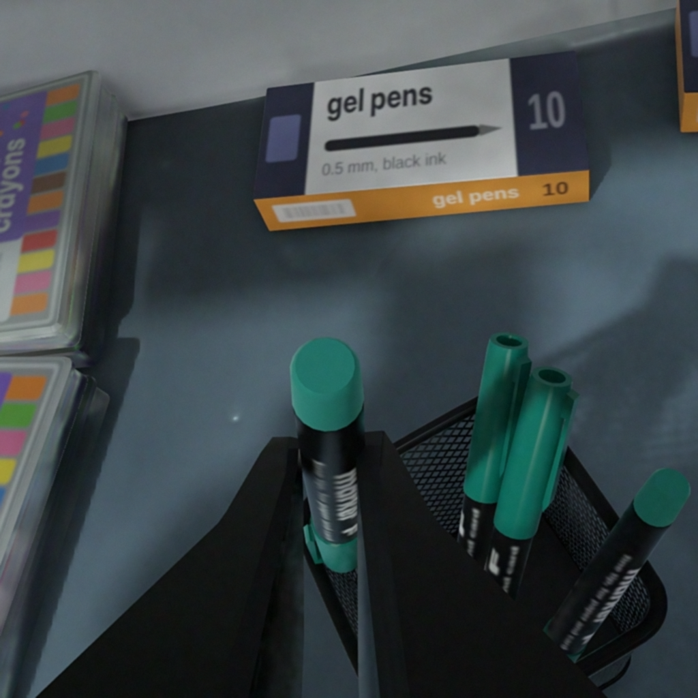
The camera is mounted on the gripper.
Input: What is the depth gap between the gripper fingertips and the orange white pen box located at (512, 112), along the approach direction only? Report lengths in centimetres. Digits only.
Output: 28.1
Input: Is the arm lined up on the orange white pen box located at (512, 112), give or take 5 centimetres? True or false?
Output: False.
